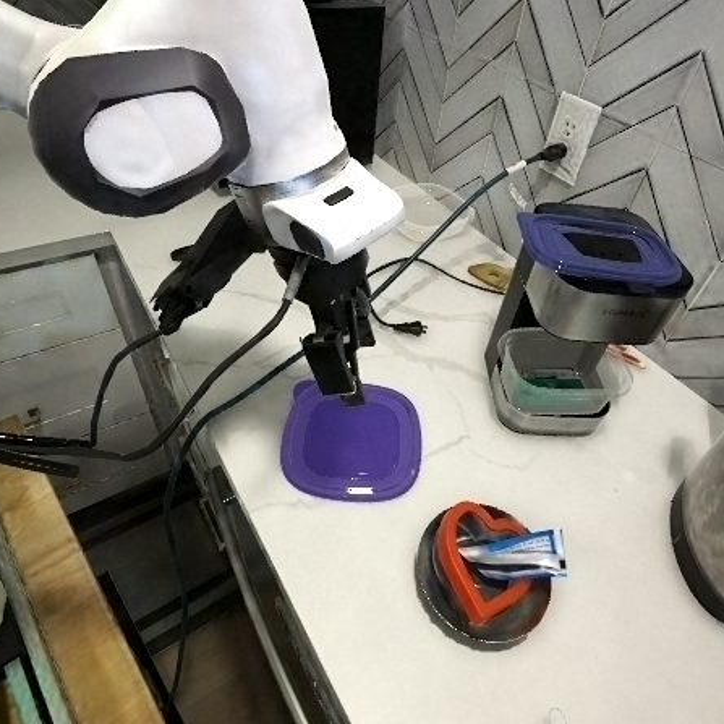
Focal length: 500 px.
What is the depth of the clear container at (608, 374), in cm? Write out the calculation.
Real size ~ 15.5 cm
Edges: (500, 370), (631, 370)
Size in pixels = 631 - 500 = 131 px
Depth = focal length * real size / size in pixels = 500 * 15.5 / 131 = 59.2 cm
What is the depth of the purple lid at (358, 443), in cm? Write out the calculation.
Real size ~ 16.9 cm
Edges: (282, 437), (421, 448)
Size in pixels = sqrt((421 - 282)**2 + (448 - 437)**2) = 139 px
Depth = focal length * real size / size in pixels = 500 * 16.9 / 139 = 60.8 cm
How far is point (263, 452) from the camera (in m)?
0.595
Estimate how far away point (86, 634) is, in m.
0.604
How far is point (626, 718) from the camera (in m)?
0.439
